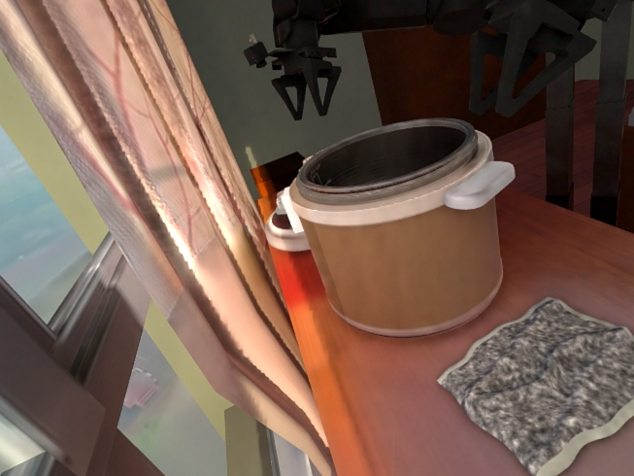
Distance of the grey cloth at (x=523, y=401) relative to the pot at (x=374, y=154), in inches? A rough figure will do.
16
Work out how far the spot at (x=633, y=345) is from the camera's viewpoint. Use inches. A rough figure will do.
15
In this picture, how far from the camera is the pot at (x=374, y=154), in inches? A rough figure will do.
23
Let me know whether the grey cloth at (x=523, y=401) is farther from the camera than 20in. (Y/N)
N.
